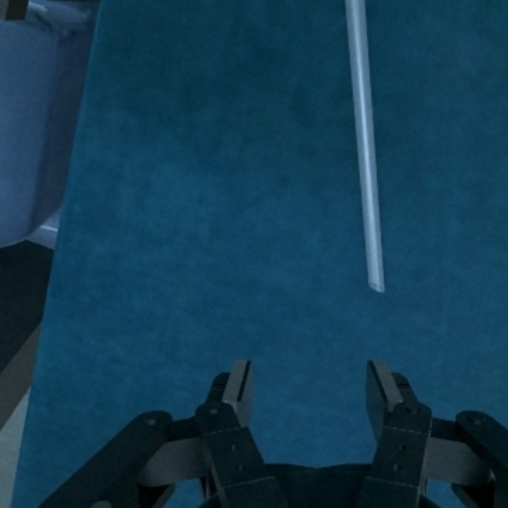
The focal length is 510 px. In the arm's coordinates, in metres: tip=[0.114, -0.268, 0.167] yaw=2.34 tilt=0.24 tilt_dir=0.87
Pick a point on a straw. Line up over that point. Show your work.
Straw: at (366, 141)
Spot straight below the gripper: (298, 232)
Gap right in the image ≈ 0.041 m
Gap up in the image ≈ 0.064 m
Image right, in the arm's axes = (cos(yaw), sin(yaw)) = (cos(2.34), sin(2.34)) = (-0.696, 0.718)
Image up, in the arm's axes = (-sin(yaw), cos(yaw)) = (-0.718, -0.696)
Move = gap right × image right + gap up × image up = 0.041 × (-0.696, 0.718) + 0.064 × (-0.718, -0.696) = (-0.074, -0.015) m
Target = tip + move = (0.114, -0.268) + (-0.074, -0.015) = (0.040, -0.283) m
Distance to move = √((-0.074)² + (-0.015)²) = 0.076 m
Lined up before the move (within 0.02 m)? 0.076 ≥ 0.02, so no
